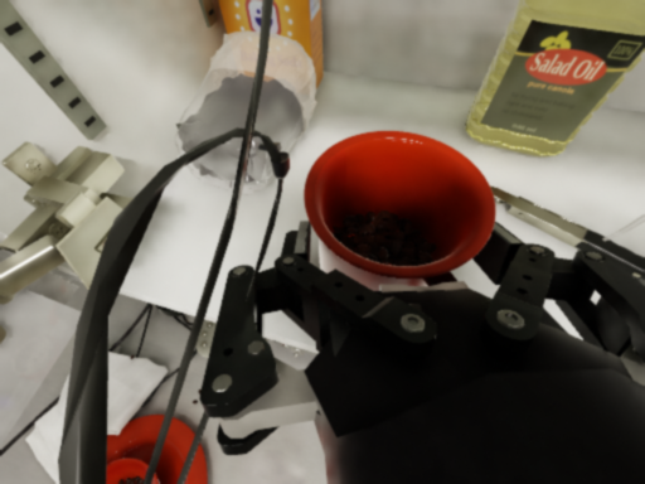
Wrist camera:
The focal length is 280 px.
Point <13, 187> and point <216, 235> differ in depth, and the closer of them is point <13, 187>.
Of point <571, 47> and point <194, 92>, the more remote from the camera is point <194, 92>.
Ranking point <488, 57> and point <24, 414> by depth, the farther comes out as point <24, 414>.
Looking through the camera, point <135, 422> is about five hundred seventy-two millimetres away.
